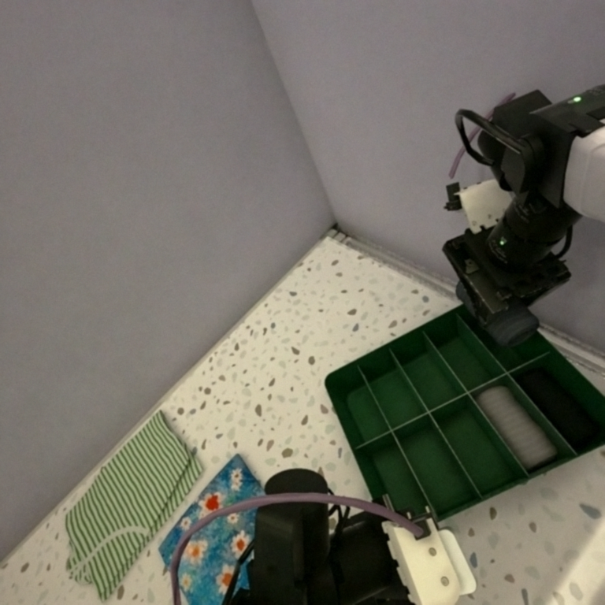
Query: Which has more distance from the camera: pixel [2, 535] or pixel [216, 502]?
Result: pixel [2, 535]
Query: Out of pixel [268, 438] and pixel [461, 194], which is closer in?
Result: pixel [461, 194]
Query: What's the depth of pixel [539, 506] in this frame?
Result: about 43 centimetres
